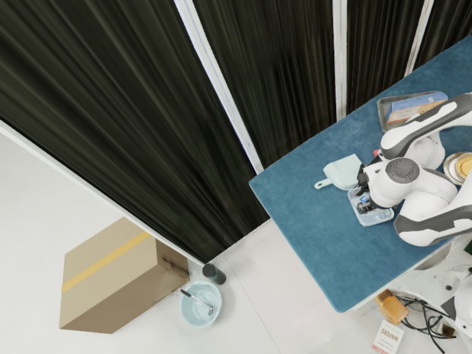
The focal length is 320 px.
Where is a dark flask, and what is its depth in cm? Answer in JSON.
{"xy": [214, 273], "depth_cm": 169.7}
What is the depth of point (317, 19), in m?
1.080
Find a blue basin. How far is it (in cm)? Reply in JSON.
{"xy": [202, 315], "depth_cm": 181.3}
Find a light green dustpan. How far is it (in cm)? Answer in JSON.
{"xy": [348, 173], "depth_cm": 120.4}
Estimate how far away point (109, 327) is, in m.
1.804
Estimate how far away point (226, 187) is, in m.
1.389
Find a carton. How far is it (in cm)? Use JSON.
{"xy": [121, 270], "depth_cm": 159.0}
